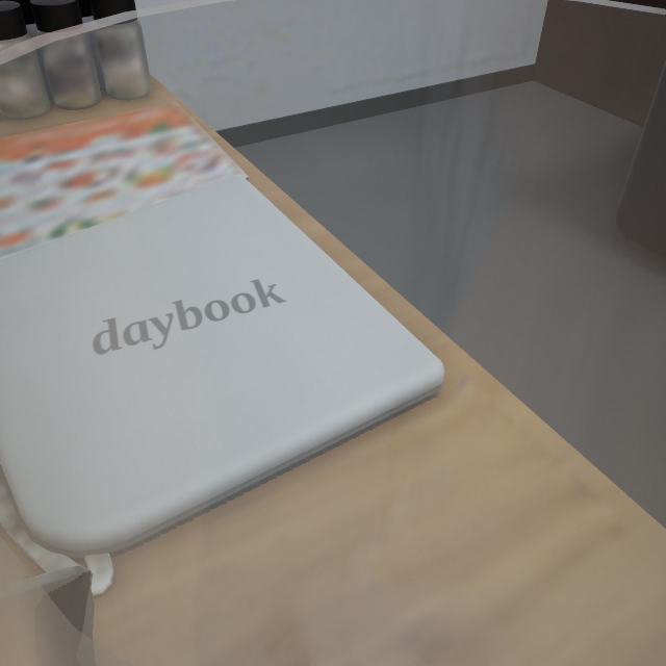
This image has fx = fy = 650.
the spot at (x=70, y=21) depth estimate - 0.518 m.
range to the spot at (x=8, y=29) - 0.499 m.
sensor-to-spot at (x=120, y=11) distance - 0.533 m.
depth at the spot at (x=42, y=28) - 0.518 m.
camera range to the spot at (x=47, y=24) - 0.514 m.
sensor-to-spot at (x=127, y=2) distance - 0.533 m.
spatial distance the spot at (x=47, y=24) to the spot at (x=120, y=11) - 0.058 m.
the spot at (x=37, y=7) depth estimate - 0.508 m.
